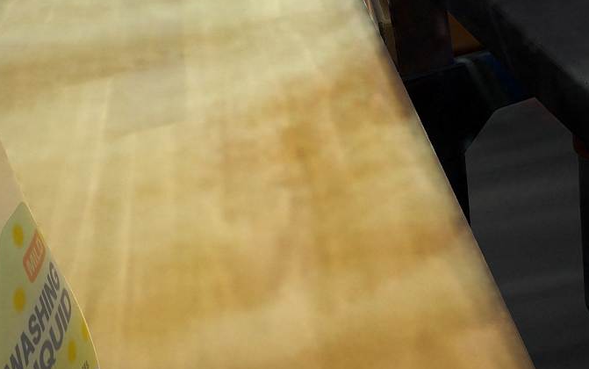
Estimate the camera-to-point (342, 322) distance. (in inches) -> 10.2
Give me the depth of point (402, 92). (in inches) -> 14.1
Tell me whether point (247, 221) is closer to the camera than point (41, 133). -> yes
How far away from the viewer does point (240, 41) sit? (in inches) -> 16.6
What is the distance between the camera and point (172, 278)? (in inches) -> 11.4
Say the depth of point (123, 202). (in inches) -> 13.0
